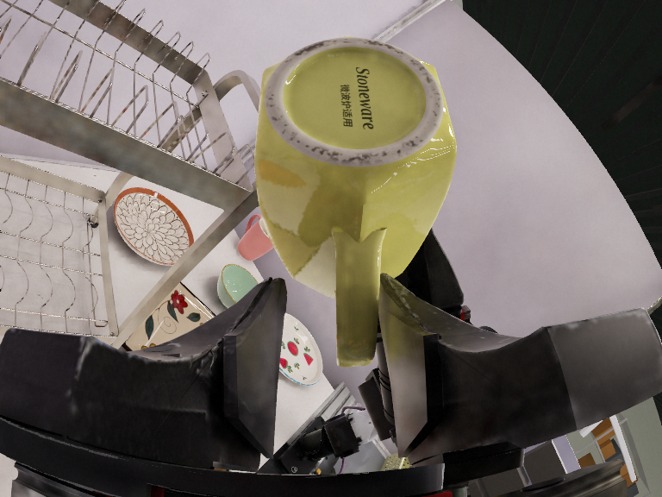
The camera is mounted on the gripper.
Do you know how far the fingertips are from the silver dish rack near column 40, row 120?
a: 0.139 m b: 0.201 m c: 0.420 m d: 0.291 m
b: 0.201 m
Would lining up on pixel column 379, row 110 mean heading right?
a: No b: Yes
b: Yes
Under 0.1 m from my fingertips to pixel column 351, row 79?
a: Yes b: No
a: Yes
